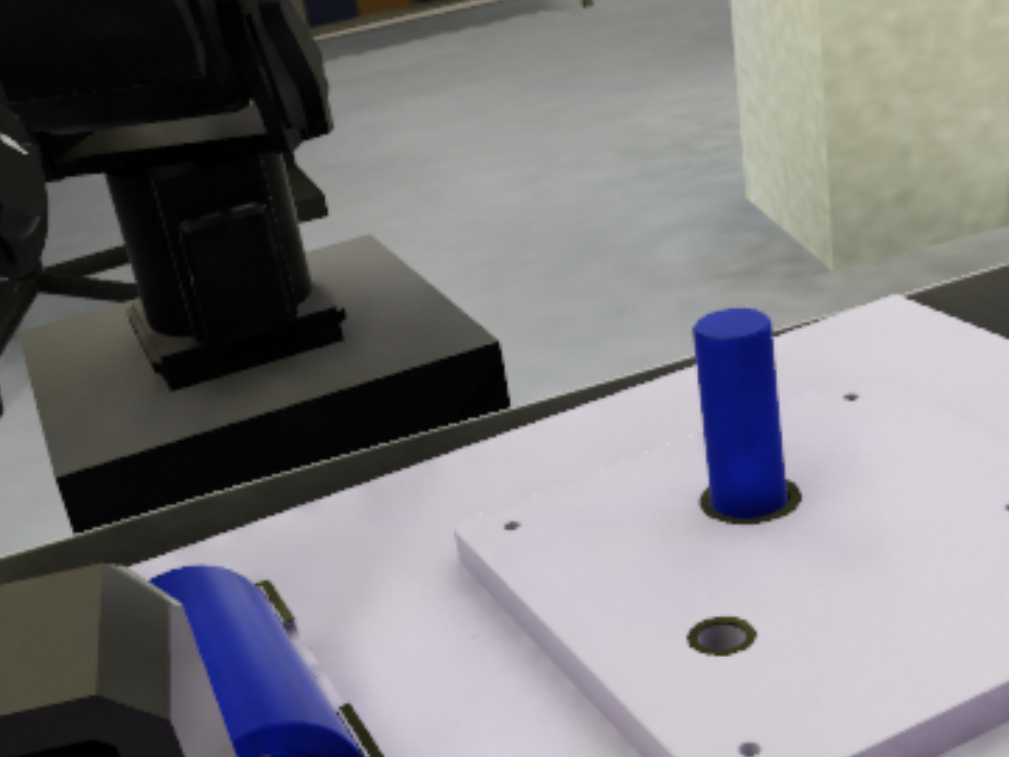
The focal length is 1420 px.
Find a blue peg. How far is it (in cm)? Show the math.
Position in the image: (721, 379)
Edges: (730, 308), (749, 518)
Span in pixels = sqrt((749 - 730)**2 + (518 - 308)**2) = 211 px
Physical span ~ 4.4 cm
Distance = focal length * physical span / span in pixels = 1420 * 4.4 / 211 = 29.6 cm
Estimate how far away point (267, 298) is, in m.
0.45
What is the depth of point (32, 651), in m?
0.14
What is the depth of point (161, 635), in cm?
14.4
